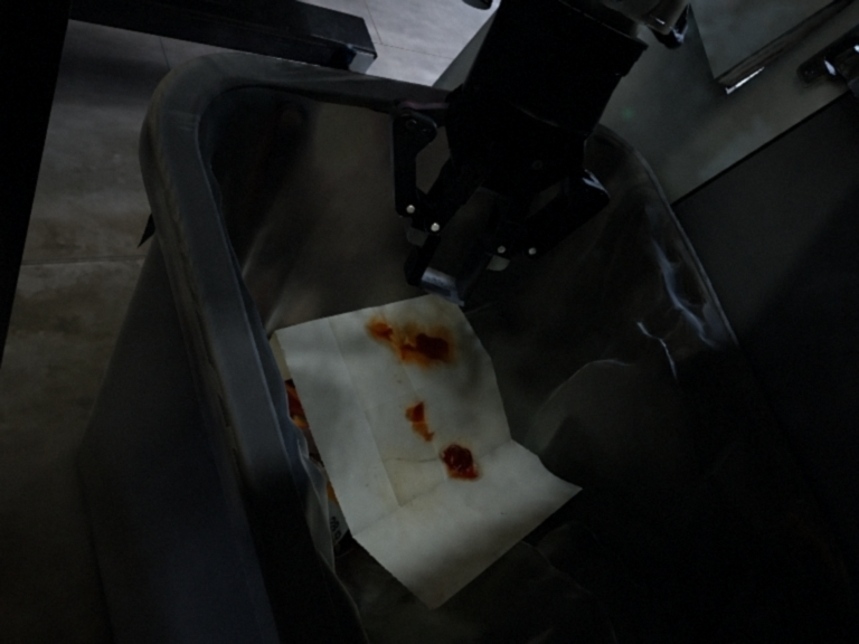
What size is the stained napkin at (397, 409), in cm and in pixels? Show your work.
Physical size ~ 19.8 cm
Edge pixels: (334, 316), (498, 558)
Size in pixels = sqrt((498 - 334)**2 + (558 - 316)**2) = 292 px
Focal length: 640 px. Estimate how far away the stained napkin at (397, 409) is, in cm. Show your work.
Distance from the camera = focal length * physical size / size in pixels = 640 * 19.8 / 292 = 43.4 cm
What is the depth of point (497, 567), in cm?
42.1
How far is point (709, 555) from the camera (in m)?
0.443
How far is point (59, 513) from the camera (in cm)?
66.1
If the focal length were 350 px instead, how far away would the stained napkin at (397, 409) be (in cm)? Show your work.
Distance from the camera = focal length * physical size / size in pixels = 350 * 19.8 / 292 = 23.7 cm
